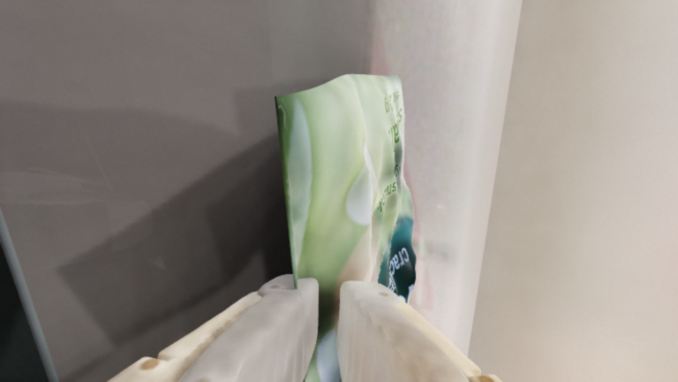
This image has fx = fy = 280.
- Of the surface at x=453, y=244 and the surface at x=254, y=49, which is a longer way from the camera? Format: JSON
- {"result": "surface at x=453, y=244"}
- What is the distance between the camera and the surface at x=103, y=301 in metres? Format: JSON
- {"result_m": 0.10}
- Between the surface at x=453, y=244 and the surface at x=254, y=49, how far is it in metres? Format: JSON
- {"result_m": 0.49}
